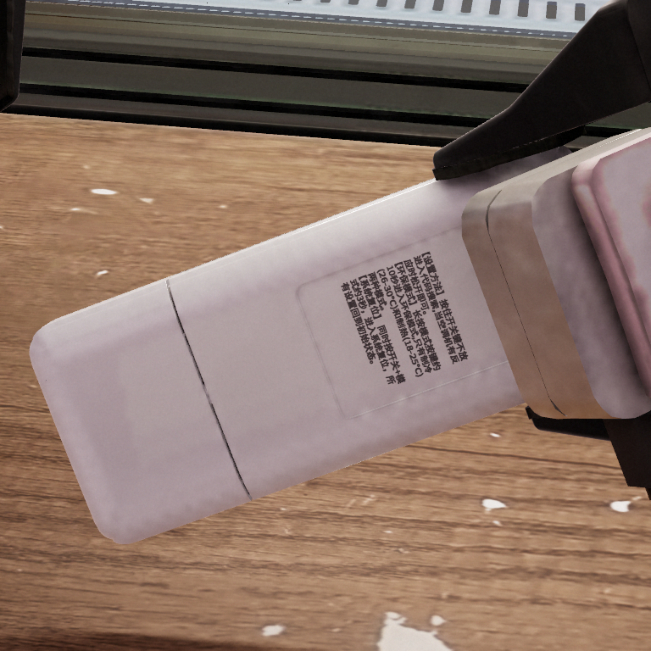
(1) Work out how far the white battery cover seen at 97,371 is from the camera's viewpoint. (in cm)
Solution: 43.8cm
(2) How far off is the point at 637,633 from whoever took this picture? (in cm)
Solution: 46.4cm
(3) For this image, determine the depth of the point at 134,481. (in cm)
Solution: 44.1cm
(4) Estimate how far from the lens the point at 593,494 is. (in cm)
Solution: 50.9cm
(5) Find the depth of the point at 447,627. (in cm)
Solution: 46.4cm
